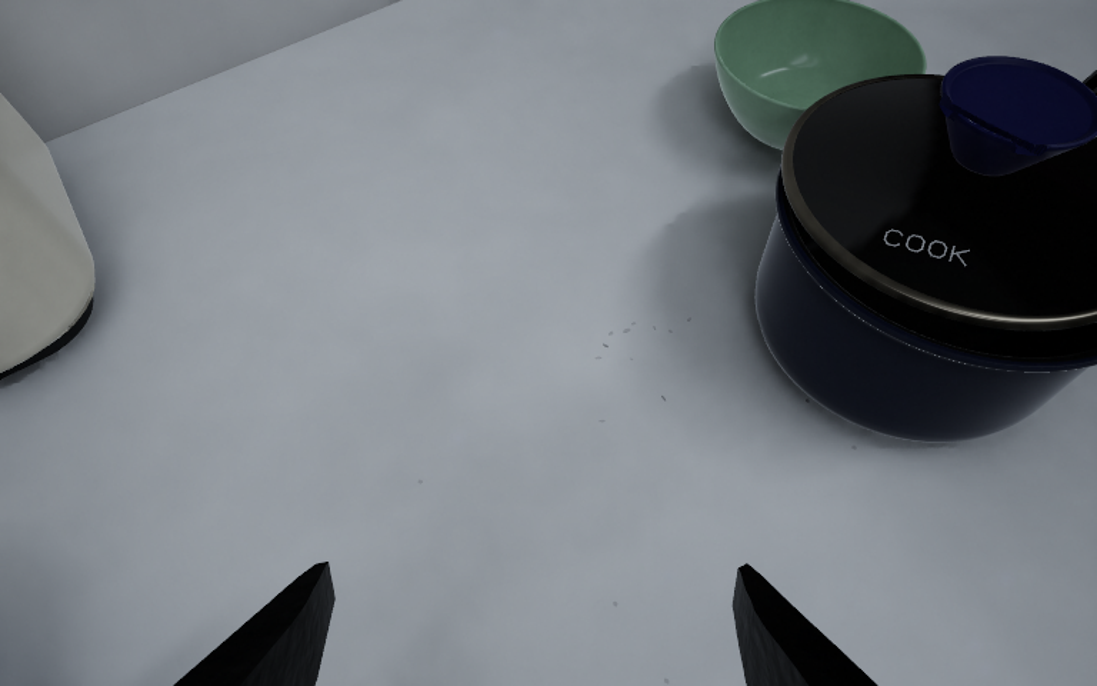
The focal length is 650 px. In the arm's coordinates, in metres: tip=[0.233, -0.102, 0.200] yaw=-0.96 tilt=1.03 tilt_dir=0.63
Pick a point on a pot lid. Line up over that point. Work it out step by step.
Pot lid: pixel (963, 156)
Where the gripper would land: (551, 679)
Offset right in the image ≈ 0.174 m
Offset up in the image ≈ 0.180 m
Image right, in the arm's axes = (cos(yaw), sin(yaw)) = (cos(-0.96), sin(-0.96)) = (0.574, -0.819)
Image up, in the arm's axes = (-sin(yaw), cos(yaw)) = (0.819, 0.574)
Move = offset right · image right + offset up · image up = 0.174 · (0.574, -0.819) + 0.180 · (0.819, 0.574) = (0.247, -0.039) m
Target = tip + move = (0.233, -0.102) + (0.247, -0.039) = (0.480, -0.141) m
Length of the move = √(0.247² + (-0.039)²) = 0.250 m
Lined up before moving (within 0.02 m)? 0.250 ≥ 0.02, so no
